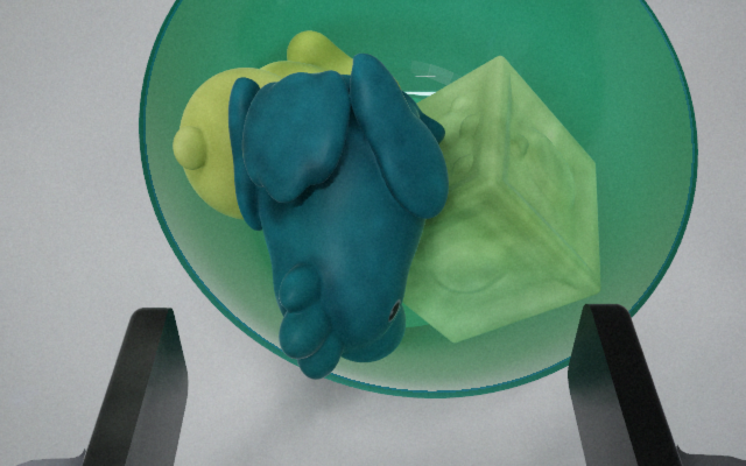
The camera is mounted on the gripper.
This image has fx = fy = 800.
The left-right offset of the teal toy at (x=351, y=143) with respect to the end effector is 6 millimetres to the left.
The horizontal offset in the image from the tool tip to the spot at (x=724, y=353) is 125 millimetres to the right.
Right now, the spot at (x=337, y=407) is 142 millimetres from the gripper tips.
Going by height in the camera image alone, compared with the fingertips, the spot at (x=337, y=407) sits lower.
